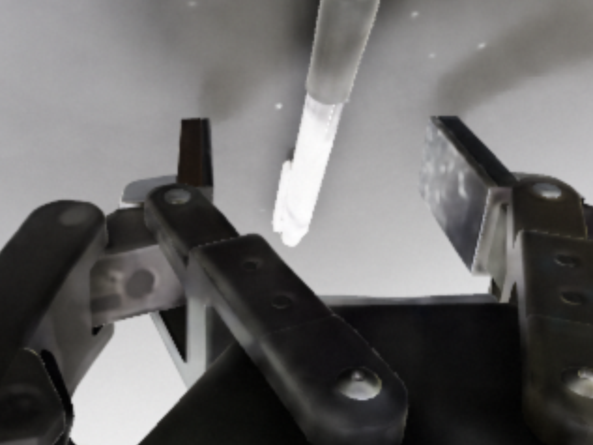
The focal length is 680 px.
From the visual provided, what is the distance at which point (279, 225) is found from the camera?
22.3 centimetres

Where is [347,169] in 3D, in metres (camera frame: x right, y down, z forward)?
(0.015, -0.016, 0.210)

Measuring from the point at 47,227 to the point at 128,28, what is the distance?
57 millimetres

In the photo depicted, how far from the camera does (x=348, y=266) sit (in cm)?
27.5

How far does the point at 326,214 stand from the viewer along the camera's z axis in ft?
0.770

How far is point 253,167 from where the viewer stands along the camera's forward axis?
8.04 inches

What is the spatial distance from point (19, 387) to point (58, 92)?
0.101 metres

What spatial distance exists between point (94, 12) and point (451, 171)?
8.6cm

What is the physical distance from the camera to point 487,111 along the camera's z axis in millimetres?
190

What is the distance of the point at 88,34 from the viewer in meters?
0.147

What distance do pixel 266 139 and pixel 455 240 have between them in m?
0.060

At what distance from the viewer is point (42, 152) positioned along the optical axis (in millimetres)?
187

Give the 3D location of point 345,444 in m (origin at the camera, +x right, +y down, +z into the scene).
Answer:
(0.005, 0.023, 0.077)

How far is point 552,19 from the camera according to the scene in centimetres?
16.0

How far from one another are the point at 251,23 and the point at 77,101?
0.051m

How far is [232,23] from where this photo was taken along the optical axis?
149 mm

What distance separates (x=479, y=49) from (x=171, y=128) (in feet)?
0.261

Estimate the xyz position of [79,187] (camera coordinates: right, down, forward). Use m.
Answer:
(-0.068, -0.011, 0.206)
